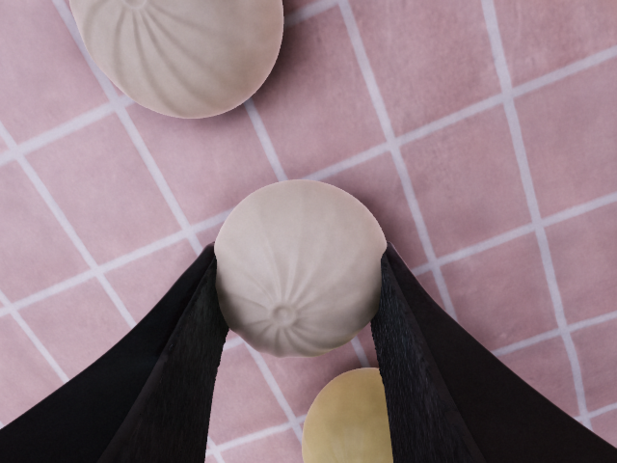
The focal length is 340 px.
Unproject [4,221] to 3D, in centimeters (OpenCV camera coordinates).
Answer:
(-10.9, -0.4, 12.3)

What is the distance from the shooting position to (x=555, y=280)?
0.132 m

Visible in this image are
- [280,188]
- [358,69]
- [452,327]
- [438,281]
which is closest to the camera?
[452,327]

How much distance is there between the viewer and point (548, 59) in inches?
4.23

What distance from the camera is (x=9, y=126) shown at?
0.372 ft

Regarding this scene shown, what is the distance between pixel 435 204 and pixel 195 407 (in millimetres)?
98

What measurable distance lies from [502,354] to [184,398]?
127 mm

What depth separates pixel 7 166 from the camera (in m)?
0.117

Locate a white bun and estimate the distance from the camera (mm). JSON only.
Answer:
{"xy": [276, 241], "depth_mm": 80}

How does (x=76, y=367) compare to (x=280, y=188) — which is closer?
(x=280, y=188)

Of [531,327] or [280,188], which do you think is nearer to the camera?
[280,188]

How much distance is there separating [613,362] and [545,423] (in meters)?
0.132

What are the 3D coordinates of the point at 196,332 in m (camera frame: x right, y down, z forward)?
(-0.025, 0.023, 0.077)

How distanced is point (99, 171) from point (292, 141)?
67mm

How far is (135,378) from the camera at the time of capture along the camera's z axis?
58 millimetres

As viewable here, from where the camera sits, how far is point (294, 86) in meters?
0.111

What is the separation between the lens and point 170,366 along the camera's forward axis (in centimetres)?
6.3

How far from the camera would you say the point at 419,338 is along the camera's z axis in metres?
0.066
